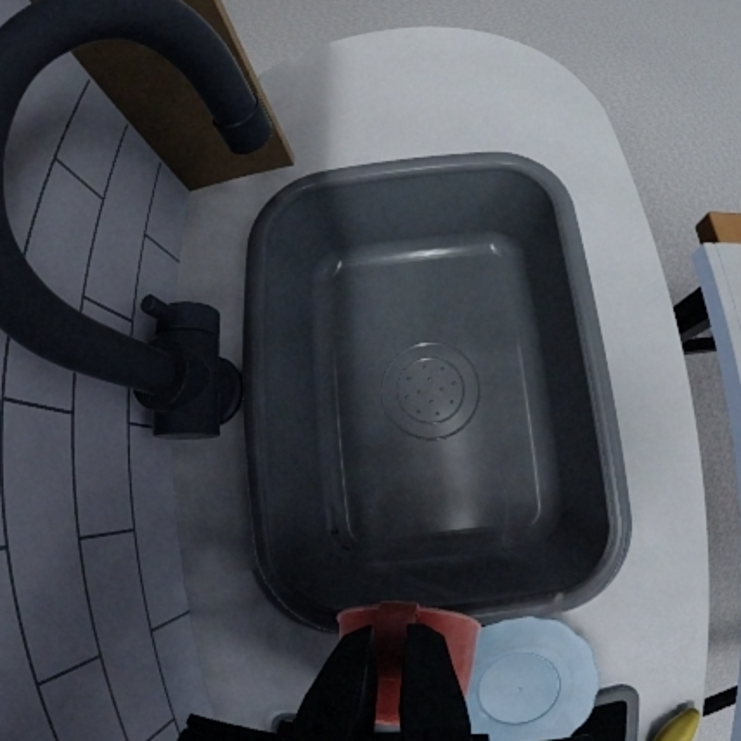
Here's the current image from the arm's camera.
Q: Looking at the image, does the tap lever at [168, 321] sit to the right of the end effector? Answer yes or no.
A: No
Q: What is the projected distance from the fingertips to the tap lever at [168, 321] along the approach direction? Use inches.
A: 3.0 inches
